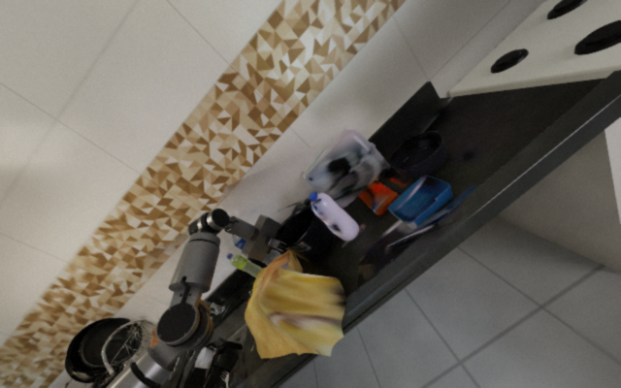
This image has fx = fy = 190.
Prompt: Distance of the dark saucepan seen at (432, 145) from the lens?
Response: ~747 millimetres.

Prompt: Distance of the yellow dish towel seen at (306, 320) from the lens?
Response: ~561 millimetres.

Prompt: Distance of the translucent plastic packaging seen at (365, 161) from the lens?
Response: ~831 millimetres.

